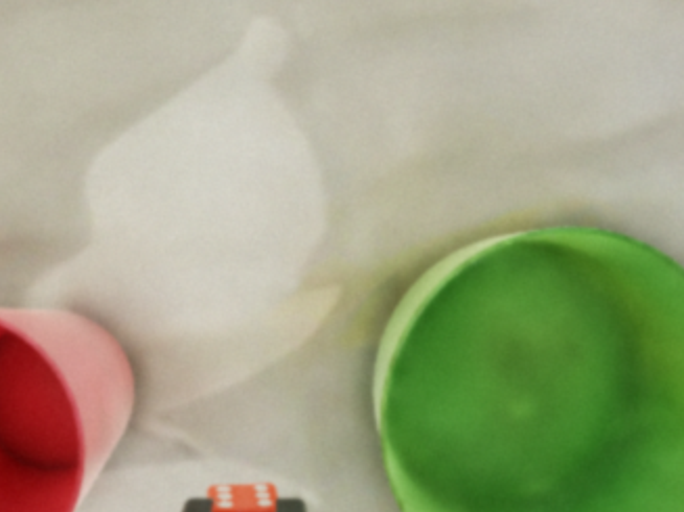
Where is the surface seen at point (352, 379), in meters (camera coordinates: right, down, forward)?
(0.003, 0.043, 0.299)

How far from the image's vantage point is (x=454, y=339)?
0.311 m

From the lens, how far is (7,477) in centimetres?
28.2

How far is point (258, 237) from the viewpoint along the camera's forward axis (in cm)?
29.7

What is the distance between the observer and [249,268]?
11.73 inches

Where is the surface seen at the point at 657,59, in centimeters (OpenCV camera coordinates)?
(11.1, -7.0, 29.8)

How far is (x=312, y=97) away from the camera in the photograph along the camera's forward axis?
0.285m

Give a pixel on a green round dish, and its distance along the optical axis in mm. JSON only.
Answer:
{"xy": [507, 419], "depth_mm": 319}

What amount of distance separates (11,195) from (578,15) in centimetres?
21.3

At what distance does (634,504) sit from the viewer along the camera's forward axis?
0.309 meters

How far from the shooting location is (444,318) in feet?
1.015

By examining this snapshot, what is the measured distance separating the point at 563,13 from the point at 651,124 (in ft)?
0.164

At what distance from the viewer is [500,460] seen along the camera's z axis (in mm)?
321
